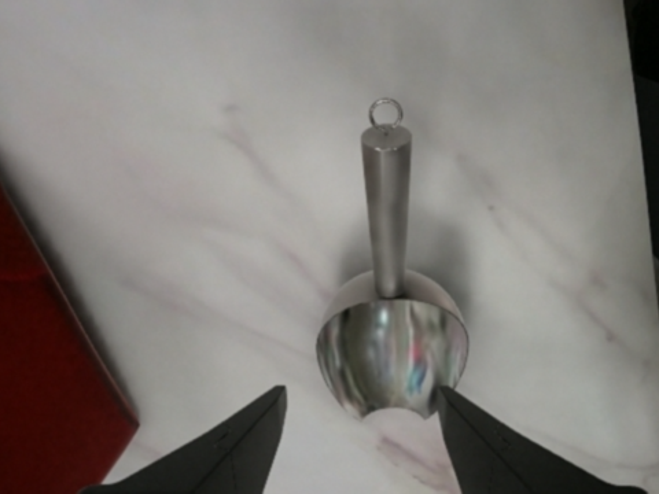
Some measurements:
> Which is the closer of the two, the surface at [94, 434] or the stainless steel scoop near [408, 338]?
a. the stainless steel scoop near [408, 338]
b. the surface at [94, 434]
a.
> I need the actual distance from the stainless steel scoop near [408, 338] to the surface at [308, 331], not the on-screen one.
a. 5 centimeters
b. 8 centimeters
b.
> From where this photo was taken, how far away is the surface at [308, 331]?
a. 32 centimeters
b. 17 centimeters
a.
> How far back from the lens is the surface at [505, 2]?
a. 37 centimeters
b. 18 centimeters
b.
